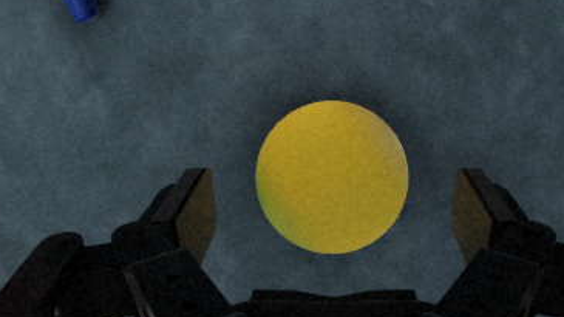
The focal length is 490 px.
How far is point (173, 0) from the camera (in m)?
0.162
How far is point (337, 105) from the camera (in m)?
0.153
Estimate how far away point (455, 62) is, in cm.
17.5
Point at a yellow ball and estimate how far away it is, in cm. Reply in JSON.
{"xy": [353, 183], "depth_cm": 14.2}
